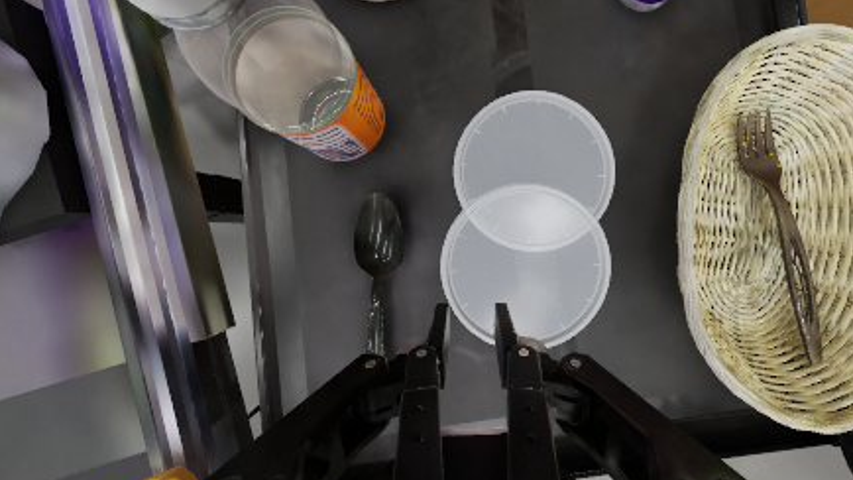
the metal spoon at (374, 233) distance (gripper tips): 3.8in
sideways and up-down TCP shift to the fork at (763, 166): right: 8.3in, then up: 3.0in
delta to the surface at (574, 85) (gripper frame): right: 3.2in, then up: 5.4in, then forward: 4.0in
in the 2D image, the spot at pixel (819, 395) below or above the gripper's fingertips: below
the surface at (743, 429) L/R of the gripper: right
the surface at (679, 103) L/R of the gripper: right
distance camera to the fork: 8.4in
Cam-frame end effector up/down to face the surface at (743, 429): down
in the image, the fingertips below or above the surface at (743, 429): above
